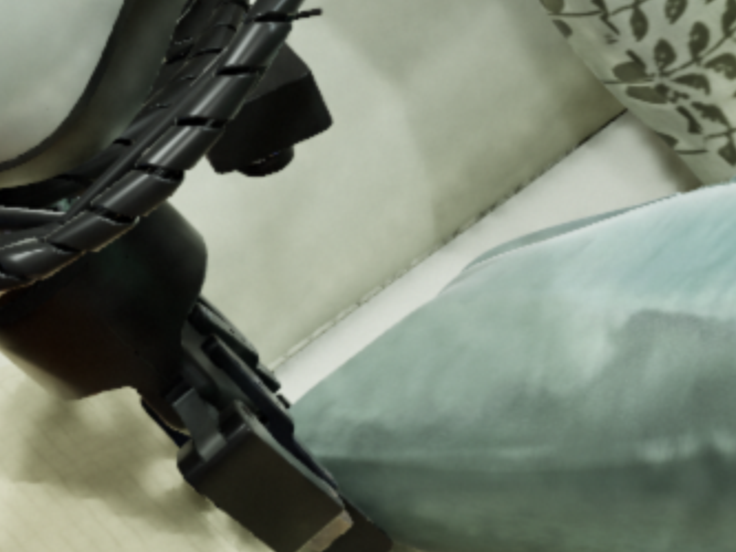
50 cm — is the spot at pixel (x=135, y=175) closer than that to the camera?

Yes

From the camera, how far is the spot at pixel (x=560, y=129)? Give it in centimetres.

108.3

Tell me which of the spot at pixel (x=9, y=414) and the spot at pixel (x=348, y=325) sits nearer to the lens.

spot at pixel (x=9, y=414)

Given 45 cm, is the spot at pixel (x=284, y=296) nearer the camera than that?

No

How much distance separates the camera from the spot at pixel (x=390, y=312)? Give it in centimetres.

102.9

